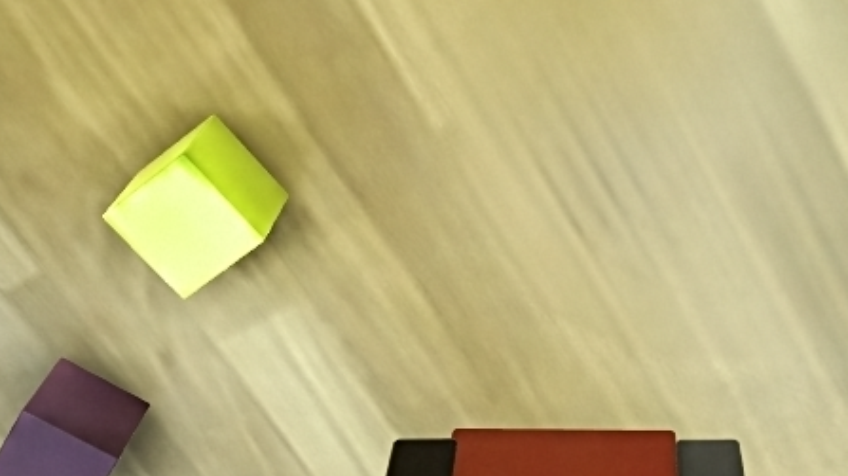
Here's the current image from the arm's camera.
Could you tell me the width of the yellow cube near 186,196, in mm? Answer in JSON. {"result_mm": 35}
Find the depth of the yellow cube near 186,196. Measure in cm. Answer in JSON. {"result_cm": 30.2}
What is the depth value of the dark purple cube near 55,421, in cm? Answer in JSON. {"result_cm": 33.0}
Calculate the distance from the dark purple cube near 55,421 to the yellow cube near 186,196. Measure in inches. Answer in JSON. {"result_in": 2.9}
